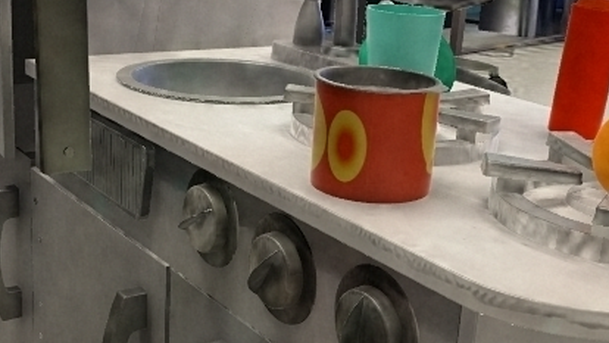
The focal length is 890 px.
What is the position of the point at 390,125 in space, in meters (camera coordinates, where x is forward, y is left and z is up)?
(0.426, -0.041, 0.022)

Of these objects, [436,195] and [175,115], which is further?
[175,115]

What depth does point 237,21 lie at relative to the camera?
84.3cm

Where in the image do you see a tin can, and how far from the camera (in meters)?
(365, 139), 0.428 meters

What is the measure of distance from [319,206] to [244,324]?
114 millimetres

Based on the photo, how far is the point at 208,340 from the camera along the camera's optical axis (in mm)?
550

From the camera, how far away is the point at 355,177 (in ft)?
1.427

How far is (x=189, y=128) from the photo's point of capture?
55.3 cm

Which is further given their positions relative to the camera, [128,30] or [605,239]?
[128,30]

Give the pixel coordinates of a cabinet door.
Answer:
(78, 321)

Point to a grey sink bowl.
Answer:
(227, 84)

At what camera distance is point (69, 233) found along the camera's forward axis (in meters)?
0.707

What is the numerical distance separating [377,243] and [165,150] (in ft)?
0.694

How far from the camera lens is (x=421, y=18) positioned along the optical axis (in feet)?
1.718

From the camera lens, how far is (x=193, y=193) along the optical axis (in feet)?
1.726

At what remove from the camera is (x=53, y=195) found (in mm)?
725

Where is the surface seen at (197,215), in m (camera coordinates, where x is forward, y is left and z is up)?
(0.514, 0.061, -0.025)

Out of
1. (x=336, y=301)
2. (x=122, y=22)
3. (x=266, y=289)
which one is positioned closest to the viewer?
(x=336, y=301)

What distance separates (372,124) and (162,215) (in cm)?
20.6
